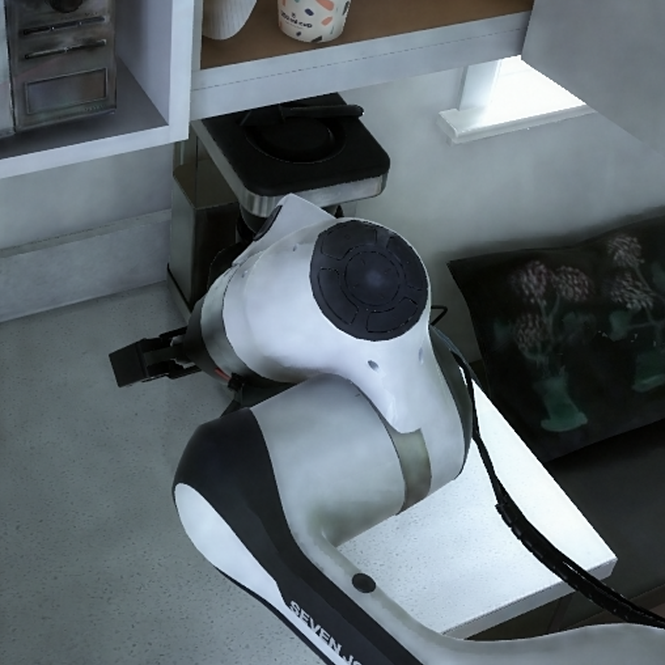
Prompt: Can you estimate how far the spot at pixel (602, 543) is from the black coffee scoop @ (279, 111)?
1: 2.0 ft 2: 7.9 ft 3: 3.2 ft 4: 5.0 ft
Response: 1

Prompt: Give me the range from the camera to the black coffee scoop @ (279, 111).
1: 4.5 ft 2: 2.7 ft
Response: 1

Prompt: camera to the spot at pixel (543, 331) distance pls
1: 6.4 ft 2: 4.1 ft
Response: 1

